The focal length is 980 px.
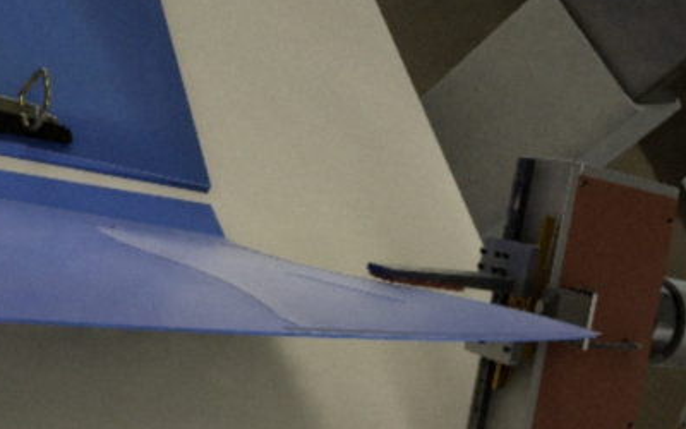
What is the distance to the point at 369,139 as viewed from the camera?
0.76 m

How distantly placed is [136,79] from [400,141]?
25.0cm

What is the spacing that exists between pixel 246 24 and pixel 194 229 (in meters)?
0.23

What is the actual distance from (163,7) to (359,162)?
0.17 meters

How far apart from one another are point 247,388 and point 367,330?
9.28 inches

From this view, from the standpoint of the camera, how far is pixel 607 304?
19.89 inches

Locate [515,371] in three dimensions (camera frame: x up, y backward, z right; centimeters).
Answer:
(-8.0, -49.5, 8.8)

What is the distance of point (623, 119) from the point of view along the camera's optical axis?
82.2 cm

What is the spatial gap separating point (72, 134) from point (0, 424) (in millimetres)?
180

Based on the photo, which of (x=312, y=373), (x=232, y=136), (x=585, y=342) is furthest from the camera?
(x=232, y=136)

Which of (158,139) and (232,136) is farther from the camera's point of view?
(232,136)

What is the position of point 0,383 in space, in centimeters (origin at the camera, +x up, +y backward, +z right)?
(-7.2, -43.6, -14.5)

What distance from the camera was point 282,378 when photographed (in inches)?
21.53

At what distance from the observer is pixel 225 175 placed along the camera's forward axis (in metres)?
0.62

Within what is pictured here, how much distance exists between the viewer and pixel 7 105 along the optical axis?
52.1cm

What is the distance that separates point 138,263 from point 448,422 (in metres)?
0.30

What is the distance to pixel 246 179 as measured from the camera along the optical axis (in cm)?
63.0

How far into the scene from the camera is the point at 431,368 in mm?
641

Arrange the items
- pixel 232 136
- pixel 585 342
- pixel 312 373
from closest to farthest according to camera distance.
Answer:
pixel 585 342, pixel 312 373, pixel 232 136

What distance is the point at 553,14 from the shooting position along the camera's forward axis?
2.760ft

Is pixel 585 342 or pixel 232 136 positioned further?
pixel 232 136

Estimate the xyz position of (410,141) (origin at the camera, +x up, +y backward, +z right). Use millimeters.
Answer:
(60, -803, 56)
